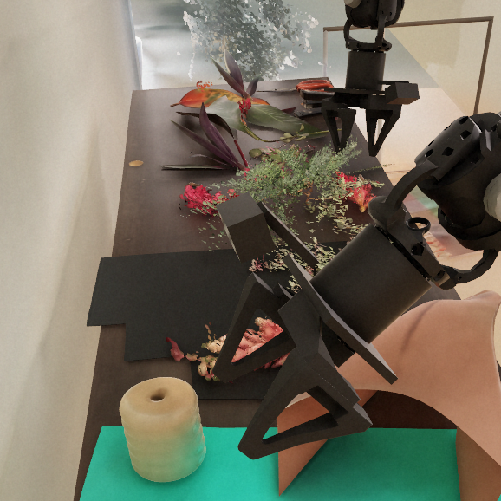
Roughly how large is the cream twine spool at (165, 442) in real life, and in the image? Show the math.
Actual size ≈ 10.0 cm
Edges: (153, 378), (173, 480)
Size in pixels = √((173 - 153)² + (480 - 378)²) = 104 px
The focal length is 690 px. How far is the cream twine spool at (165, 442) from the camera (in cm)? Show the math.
Depth = focal length × actual size / size in pixels = 690 × 10.0 / 104 = 66.3 cm
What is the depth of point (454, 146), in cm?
40.6
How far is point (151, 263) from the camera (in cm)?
100.7
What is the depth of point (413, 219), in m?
1.066
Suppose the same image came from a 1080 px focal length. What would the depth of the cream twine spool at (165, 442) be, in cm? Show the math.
Depth = focal length × actual size / size in pixels = 1080 × 10.0 / 104 = 103.8 cm
